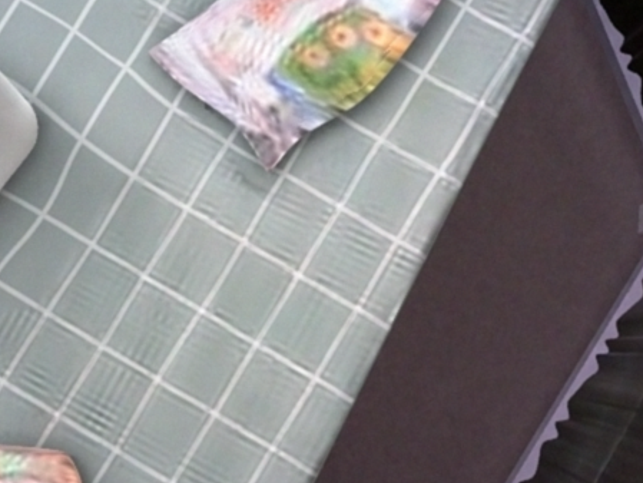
From the surface at (444,122), how far is the white snack bag @ (295,50) (cm)? Answer: 10.6 cm
The surface at (72,281) closer than the surface at (585,363)? Answer yes or no. Answer: Yes
How far away does the white snack bag @ (295,50) sit from the point where this was shot (cm)? Answer: 68.5 cm
How far is the surface at (139,389) from where the picture was taken (cm)? Answer: 70.9 cm
The surface at (444,122) is how far from the camera (cm)? Answer: 72.6 cm
